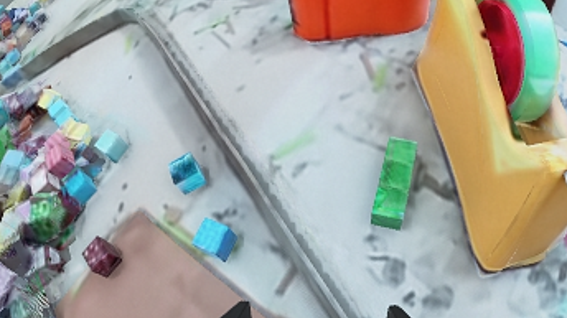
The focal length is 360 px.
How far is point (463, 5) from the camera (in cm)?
18.8
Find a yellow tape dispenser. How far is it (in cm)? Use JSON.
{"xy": [473, 98], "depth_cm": 20.1}
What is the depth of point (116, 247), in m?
0.246
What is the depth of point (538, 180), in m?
0.145
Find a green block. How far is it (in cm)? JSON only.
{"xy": [396, 203], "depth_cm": 22.3}
